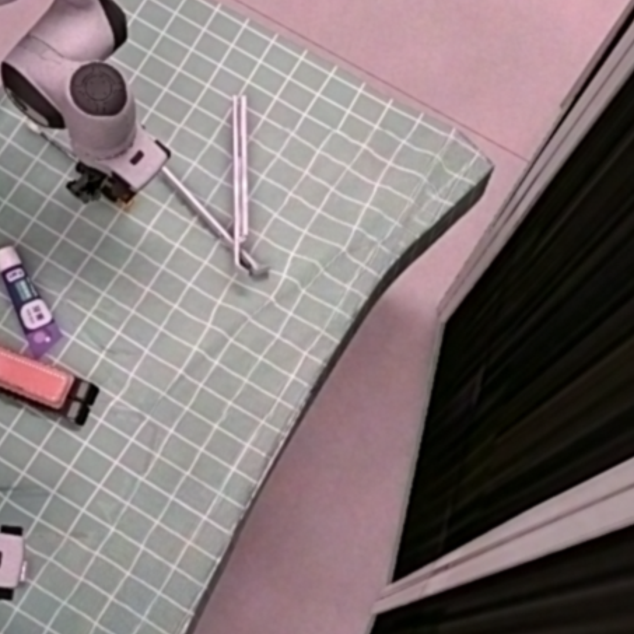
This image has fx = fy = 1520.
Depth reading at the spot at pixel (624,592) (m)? 1.18
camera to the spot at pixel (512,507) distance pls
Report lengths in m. 1.84
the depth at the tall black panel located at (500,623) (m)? 1.62
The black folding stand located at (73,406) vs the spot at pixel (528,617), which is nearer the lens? spot at pixel (528,617)
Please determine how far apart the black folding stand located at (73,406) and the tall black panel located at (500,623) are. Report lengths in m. 0.77
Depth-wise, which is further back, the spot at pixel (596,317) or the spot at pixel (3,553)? spot at pixel (3,553)
